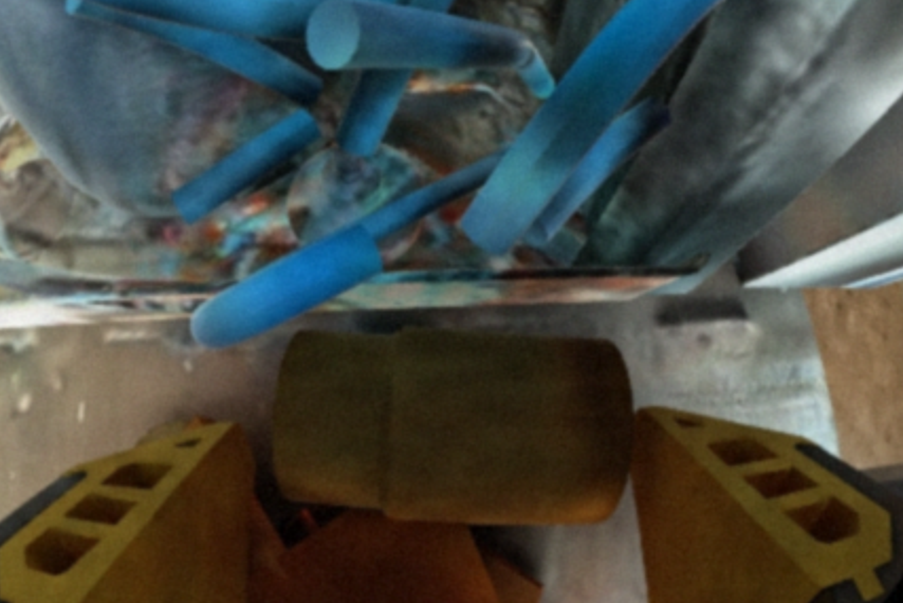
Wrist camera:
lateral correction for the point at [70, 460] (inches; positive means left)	4
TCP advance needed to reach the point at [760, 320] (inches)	2
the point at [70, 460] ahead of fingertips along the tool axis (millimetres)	8
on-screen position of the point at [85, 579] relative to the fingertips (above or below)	below
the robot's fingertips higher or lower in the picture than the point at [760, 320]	lower
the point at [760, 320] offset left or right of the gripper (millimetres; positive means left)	-106
